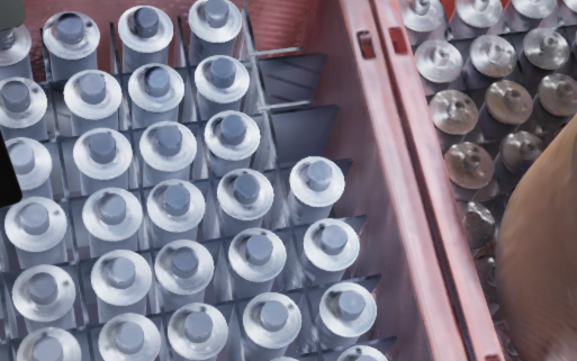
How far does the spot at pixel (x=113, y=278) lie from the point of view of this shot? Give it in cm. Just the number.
56.2
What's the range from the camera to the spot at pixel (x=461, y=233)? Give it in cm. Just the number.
57.5
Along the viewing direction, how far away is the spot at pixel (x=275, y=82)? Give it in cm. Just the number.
69.6
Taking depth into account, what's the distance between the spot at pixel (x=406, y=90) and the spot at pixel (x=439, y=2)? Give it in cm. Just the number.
11.4
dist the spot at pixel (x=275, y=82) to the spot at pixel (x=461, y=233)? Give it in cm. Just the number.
18.6
